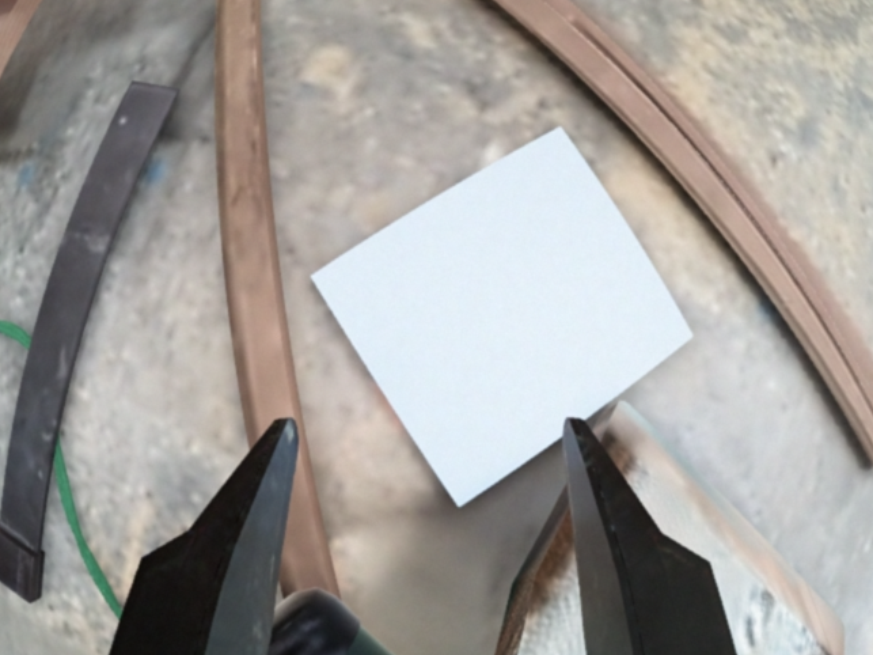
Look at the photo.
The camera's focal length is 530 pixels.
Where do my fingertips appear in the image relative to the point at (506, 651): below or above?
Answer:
Above.
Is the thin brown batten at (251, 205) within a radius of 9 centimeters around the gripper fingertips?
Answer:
No.
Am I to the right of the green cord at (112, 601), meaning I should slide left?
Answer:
Yes.
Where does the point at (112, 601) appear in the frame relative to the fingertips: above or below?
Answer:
Below.
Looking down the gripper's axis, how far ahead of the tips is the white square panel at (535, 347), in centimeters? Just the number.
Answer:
11.5
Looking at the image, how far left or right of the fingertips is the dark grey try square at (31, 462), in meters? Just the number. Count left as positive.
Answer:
+0.227
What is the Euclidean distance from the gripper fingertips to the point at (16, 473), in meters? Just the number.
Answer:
0.282
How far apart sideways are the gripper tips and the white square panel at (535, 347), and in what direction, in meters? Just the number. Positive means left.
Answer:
-0.040
